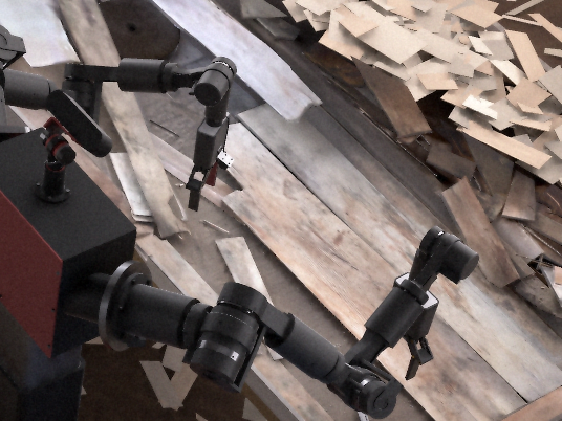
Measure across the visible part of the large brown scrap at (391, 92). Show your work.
Real size ≈ 8.0 cm
Endpoints: (376, 102), (405, 85)
Size in pixels = √((405 - 376)² + (102 - 85)²) = 34 px
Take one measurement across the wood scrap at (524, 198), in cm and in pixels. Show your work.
Real size ≈ 6.3 cm
Endpoints: (508, 193), (535, 202)
Size in pixels = √((535 - 508)² + (202 - 193)²) = 28 px
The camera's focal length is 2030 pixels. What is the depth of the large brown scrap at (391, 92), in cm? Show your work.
Depth = focal length × real size / size in pixels = 2030 × 8.0 / 34 = 477.6 cm
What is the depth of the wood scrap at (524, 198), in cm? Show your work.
Depth = focal length × real size / size in pixels = 2030 × 6.3 / 28 = 456.8 cm
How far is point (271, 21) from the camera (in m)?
4.95
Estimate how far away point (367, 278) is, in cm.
438.6
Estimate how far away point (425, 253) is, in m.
3.89
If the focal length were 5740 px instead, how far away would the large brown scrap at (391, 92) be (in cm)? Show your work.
Depth = focal length × real size / size in pixels = 5740 × 8.0 / 34 = 1350.6 cm
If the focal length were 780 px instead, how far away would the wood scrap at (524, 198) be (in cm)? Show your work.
Depth = focal length × real size / size in pixels = 780 × 6.3 / 28 = 175.5 cm
